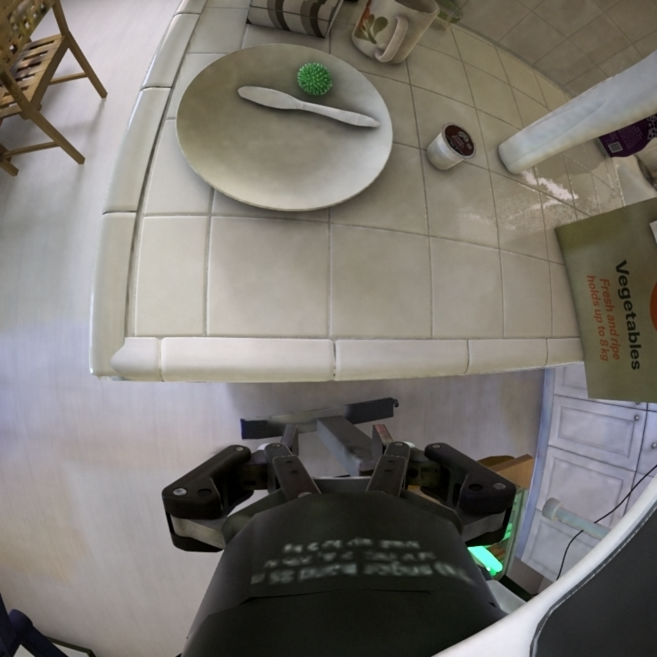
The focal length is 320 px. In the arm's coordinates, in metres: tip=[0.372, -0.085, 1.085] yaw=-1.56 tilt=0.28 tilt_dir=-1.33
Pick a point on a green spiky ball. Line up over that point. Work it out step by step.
Green spiky ball: at (319, 82)
Going straight down, the gripper lands at: (257, 351)
Error right in the picture ≈ 0.001 m
Error up in the picture ≈ 0.322 m
Picture right, in the arm's axes = (cos(yaw), sin(yaw)) = (cos(-1.56), sin(-1.56)) = (0.011, -1.000)
Picture up, in the arm's axes = (-sin(yaw), cos(yaw)) = (1.000, 0.011)
Move = error right × picture right + error up × picture up = 0.001 × (0.011, -1.000) + 0.322 × (1.000, 0.011) = (0.322, 0.003) m
Goal = tip + move = (0.372, -0.085) + (0.322, 0.003) = (0.694, -0.082) m
Distance to move = √(0.322² + 0.003²) = 0.322 m
Lined up before the move (within 0.02 m)? 0.322 ≥ 0.02, so no
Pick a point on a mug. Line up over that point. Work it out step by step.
Mug: at (377, 36)
Going straight down, the gripper lands at: (257, 351)
Error right in the picture ≈ 0.072 m
Error up in the picture ≈ 0.429 m
Picture right, in the arm's axes = (cos(yaw), sin(yaw)) = (cos(-1.56), sin(-1.56)) = (0.011, -1.000)
Picture up, in the arm's axes = (-sin(yaw), cos(yaw)) = (1.000, 0.011)
Move = error right × picture right + error up × picture up = 0.072 × (0.011, -1.000) + 0.429 × (1.000, 0.011) = (0.430, -0.067) m
Goal = tip + move = (0.372, -0.085) + (0.430, -0.067) = (0.802, -0.152) m
Distance to move = √(0.430² + (-0.067)²) = 0.435 m
Lined up before the move (within 0.02 m)? 0.435 ≥ 0.02, so no
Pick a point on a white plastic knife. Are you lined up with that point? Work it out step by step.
White plastic knife: at (256, 93)
Going straight down, the gripper lands at: (257, 351)
Error right in the picture ≈ -0.061 m
Error up in the picture ≈ 0.313 m
Picture right, in the arm's axes = (cos(yaw), sin(yaw)) = (cos(-1.56), sin(-1.56)) = (0.011, -1.000)
Picture up, in the arm's axes = (-sin(yaw), cos(yaw)) = (1.000, 0.011)
Move = error right × picture right + error up × picture up = -0.061 × (0.011, -1.000) + 0.313 × (1.000, 0.011) = (0.312, 0.064) m
Goal = tip + move = (0.372, -0.085) + (0.312, 0.064) = (0.684, -0.021) m
Distance to move = √(0.312² + 0.064²) = 0.318 m
Lined up (within 0.02 m)? 0.318 ≥ 0.02, so no
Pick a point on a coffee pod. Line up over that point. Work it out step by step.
Coffee pod: at (451, 153)
Going straight down, the gripper lands at: (257, 351)
Error right in the picture ≈ 0.147 m
Error up in the picture ≈ 0.259 m
Picture right, in the arm's axes = (cos(yaw), sin(yaw)) = (cos(-1.56), sin(-1.56)) = (0.011, -1.000)
Picture up, in the arm's axes = (-sin(yaw), cos(yaw)) = (1.000, 0.011)
Move = error right × picture right + error up × picture up = 0.147 × (0.011, -1.000) + 0.259 × (1.000, 0.011) = (0.261, -0.144) m
Goal = tip + move = (0.372, -0.085) + (0.261, -0.144) = (0.633, -0.229) m
Distance to move = √(0.261² + (-0.144)²) = 0.298 m
Lined up before the move (within 0.02 m)? 0.298 ≥ 0.02, so no
